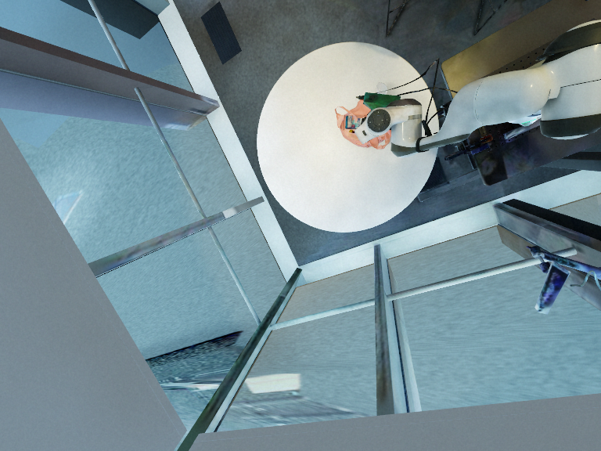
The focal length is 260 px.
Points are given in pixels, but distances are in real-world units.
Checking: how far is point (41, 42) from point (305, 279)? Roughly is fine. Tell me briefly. approx 96 in
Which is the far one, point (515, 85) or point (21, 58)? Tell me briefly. Point (21, 58), I'd say.
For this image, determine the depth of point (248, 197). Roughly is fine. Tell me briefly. Somewhere near 106 in.
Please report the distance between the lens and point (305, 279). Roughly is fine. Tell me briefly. Point (305, 279) sits about 108 in away.
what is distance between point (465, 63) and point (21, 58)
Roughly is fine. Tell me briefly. They're about 77 in apart.
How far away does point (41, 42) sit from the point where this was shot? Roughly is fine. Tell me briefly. About 46 in from the camera.
